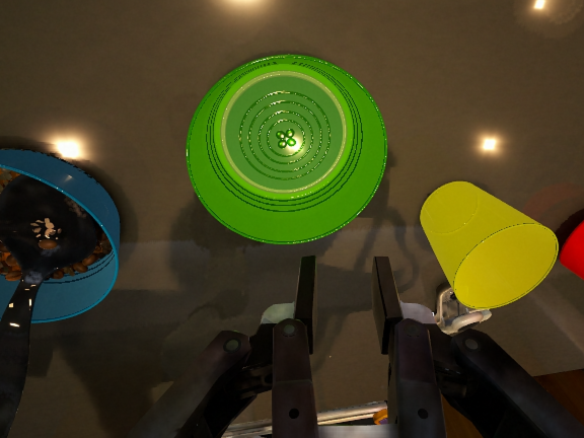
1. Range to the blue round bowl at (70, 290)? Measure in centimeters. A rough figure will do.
27cm
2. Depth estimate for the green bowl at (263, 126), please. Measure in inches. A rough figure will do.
9in
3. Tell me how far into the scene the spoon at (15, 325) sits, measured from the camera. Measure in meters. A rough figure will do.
0.24m
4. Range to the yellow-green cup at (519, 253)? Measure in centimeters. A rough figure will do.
25cm
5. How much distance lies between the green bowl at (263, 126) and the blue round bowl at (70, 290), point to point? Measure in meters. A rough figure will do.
0.18m
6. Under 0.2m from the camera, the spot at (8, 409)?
no
